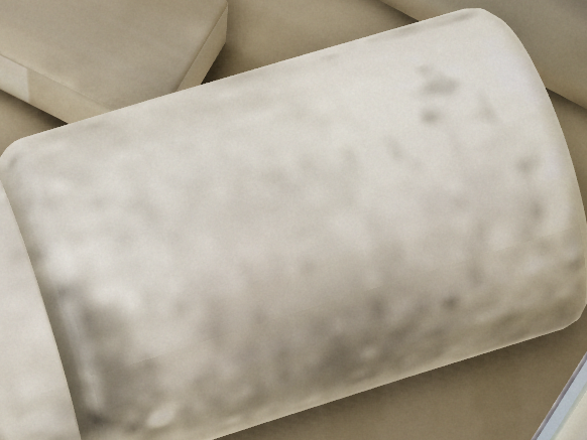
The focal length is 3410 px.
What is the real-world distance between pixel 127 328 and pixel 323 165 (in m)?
0.04

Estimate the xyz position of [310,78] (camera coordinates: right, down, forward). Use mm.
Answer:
(2, -21, 495)

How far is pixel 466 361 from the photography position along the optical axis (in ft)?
1.73

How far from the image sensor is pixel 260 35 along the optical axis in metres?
0.55

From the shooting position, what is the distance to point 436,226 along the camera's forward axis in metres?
0.49

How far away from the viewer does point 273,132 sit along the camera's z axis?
48.7 centimetres

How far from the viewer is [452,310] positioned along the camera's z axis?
1.612 feet

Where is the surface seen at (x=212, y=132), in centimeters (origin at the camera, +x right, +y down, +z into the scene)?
(-1.2, -1.3, 48.8)

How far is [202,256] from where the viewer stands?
1.573 feet

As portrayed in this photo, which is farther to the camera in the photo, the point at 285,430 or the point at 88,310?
the point at 285,430

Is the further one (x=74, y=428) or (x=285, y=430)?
(x=285, y=430)

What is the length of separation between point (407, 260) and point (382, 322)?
0.033 ft

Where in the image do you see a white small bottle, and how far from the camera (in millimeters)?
(338, 242), 483 millimeters

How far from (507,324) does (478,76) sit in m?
0.04

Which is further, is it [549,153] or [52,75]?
[52,75]

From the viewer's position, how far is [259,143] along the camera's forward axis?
486mm

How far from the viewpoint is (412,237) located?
48.5 cm

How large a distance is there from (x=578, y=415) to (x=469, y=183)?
5.6cm
